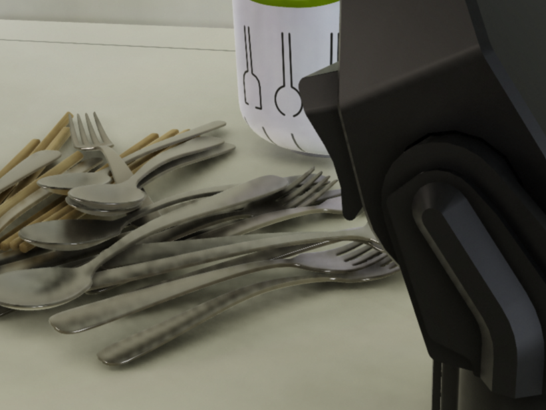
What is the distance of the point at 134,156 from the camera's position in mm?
601

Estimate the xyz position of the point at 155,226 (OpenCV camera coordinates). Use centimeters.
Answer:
(-5.6, 1.0, 48.8)

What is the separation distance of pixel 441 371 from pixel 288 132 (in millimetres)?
310

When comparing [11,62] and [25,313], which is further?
[11,62]

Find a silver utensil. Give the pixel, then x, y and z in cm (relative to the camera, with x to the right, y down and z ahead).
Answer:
[20, 291], at (-11.1, 3.8, 44.9)

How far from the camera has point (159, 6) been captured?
1022 mm

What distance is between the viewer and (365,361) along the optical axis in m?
0.405

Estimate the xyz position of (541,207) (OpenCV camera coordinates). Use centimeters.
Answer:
(6.5, 0.1, 24.9)

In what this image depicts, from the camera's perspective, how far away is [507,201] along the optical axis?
0.245m

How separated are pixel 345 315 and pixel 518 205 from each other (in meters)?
0.204

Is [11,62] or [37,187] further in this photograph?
[11,62]

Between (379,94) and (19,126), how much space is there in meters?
0.498

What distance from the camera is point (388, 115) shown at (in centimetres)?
26.3

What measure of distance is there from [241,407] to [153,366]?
0.156 feet

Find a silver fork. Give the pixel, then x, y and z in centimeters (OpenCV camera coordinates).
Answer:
(123, 173), at (-8.3, -1.8, 57.1)

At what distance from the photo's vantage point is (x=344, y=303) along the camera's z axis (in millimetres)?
451

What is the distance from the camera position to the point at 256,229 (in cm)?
51.2

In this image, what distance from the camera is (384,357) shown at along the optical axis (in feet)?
1.336

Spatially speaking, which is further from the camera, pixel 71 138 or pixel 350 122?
pixel 71 138
